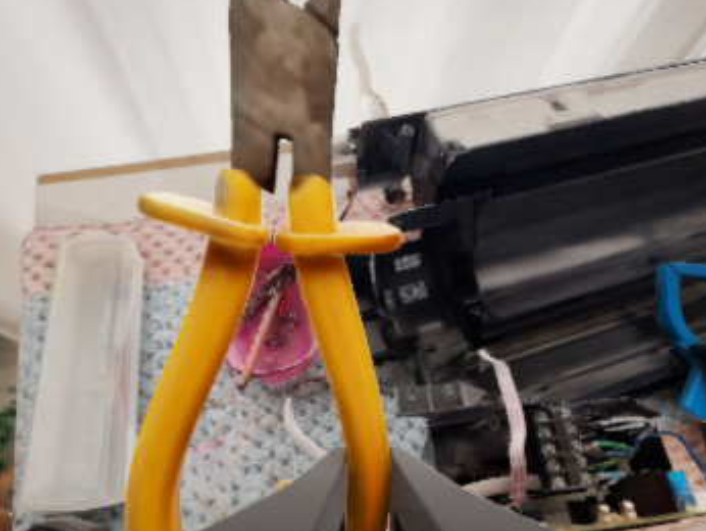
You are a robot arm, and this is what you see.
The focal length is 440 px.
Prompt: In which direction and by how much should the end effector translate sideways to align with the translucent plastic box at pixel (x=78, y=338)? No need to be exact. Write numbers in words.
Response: eight inches left

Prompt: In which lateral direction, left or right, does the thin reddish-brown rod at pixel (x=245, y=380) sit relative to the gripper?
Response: left

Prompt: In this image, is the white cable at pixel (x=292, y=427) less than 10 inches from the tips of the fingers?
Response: yes

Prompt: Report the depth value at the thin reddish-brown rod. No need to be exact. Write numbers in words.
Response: twelve inches

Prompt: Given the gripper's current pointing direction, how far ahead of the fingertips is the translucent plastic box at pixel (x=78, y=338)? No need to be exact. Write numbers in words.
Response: nine inches

